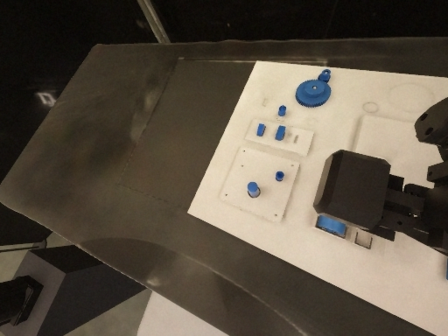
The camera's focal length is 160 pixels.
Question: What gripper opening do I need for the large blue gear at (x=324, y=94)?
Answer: Around 61 millimeters.

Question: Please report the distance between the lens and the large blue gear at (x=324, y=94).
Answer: Around 303 millimeters.

